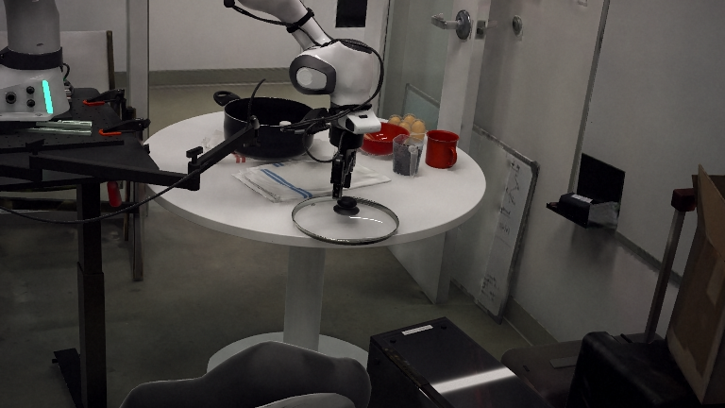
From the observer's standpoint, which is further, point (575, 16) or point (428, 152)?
point (575, 16)

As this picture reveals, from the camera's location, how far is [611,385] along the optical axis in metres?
1.91

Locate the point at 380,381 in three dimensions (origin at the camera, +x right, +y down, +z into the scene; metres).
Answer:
(0.042, 0.400, 2.145)

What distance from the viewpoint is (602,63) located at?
264.5 centimetres

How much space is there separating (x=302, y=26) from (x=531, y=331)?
1459 millimetres

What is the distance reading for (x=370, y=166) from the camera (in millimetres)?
2498

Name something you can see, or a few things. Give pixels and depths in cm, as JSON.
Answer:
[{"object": "red mug", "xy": [440, 145], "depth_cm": 250.0}, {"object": "clear measuring cup", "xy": [407, 166], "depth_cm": 243.9}, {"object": "glass lid", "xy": [358, 221], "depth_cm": 210.3}, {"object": "blue striped tea towel", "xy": [264, 178], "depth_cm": 234.0}]

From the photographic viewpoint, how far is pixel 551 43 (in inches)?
113.77

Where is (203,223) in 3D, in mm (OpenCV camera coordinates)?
(-357, 43, 2131)

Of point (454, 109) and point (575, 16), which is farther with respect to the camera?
point (454, 109)

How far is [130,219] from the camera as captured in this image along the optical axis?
369.5cm

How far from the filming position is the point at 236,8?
2045 millimetres

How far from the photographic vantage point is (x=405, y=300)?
129.92 inches

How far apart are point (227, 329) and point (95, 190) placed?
90.3cm

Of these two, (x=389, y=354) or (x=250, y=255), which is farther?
(x=250, y=255)

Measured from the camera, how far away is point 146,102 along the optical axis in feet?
11.63

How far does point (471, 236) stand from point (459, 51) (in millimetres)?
690

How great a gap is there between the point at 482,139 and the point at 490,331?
65.8 centimetres
